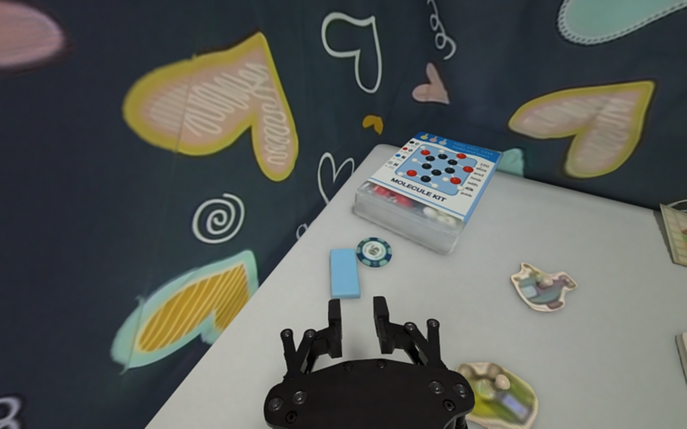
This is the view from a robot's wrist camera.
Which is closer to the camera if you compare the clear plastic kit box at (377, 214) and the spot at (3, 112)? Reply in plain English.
Comparing how far the clear plastic kit box at (377, 214) and the spot at (3, 112) are from the camera, the nearer is the spot at (3, 112).

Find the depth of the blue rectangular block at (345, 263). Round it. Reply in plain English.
In this image, the depth of the blue rectangular block at (345, 263) is roughly 28 cm.

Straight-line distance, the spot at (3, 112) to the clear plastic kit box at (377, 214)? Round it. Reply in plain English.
The distance of the spot at (3, 112) from the clear plastic kit box at (377, 214) is about 28 cm.

